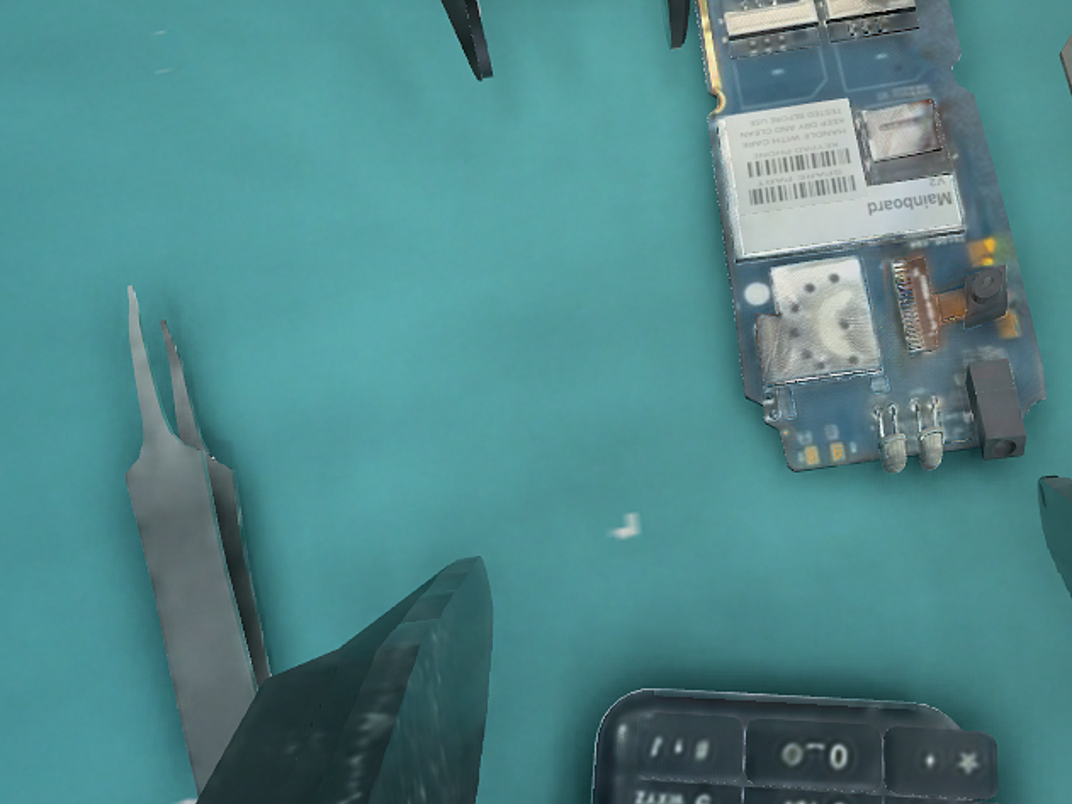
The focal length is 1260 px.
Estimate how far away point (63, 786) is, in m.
0.20
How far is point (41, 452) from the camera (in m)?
0.22
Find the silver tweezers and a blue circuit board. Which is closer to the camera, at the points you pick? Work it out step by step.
Silver tweezers: pixel (223, 672), depth ≈ 19.4 cm
Blue circuit board: pixel (875, 177), depth ≈ 22.3 cm
Comparison: 19.4 < 22.3
Closer to the camera: silver tweezers
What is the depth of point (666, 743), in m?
0.18
